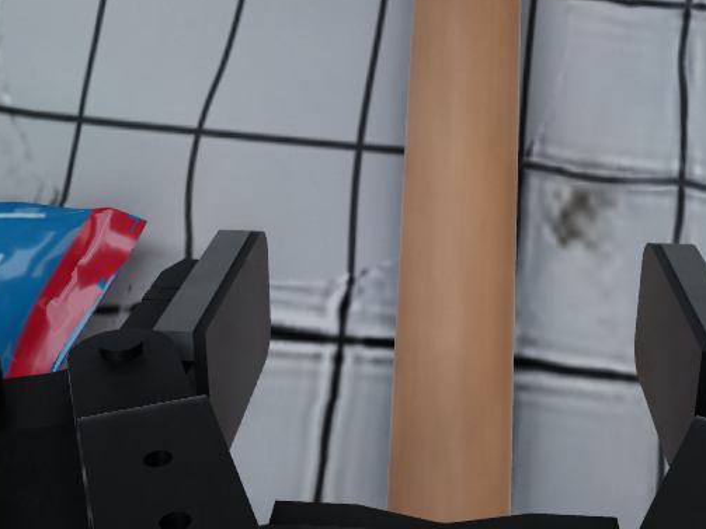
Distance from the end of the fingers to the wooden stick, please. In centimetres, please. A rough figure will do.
6 centimetres.
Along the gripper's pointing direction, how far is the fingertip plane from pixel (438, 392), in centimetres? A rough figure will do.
4 centimetres.
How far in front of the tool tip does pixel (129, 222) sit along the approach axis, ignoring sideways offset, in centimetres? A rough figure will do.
7 centimetres.
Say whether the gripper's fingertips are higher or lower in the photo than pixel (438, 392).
The gripper's fingertips are higher in the photo.
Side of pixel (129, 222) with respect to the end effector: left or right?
Left.
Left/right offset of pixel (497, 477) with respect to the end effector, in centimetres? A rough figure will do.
1 centimetre to the right.
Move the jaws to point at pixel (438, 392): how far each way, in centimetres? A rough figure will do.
0 centimetres to the left, 4 centimetres down.
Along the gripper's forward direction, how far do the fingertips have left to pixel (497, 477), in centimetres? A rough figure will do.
3 centimetres.
